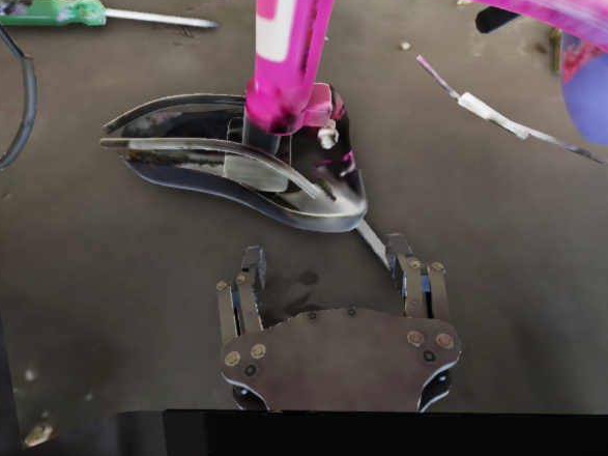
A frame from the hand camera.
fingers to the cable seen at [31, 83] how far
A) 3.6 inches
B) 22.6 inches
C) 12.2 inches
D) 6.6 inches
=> D
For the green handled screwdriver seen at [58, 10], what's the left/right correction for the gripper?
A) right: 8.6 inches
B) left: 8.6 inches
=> B
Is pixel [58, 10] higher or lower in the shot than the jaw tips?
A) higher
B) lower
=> A
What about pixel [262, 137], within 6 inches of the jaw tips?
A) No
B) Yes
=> B
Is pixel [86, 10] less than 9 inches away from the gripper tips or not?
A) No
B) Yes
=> A
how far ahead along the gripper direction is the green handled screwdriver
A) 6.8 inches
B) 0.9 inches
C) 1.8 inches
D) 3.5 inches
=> A
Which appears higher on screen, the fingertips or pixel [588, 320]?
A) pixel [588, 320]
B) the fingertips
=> B
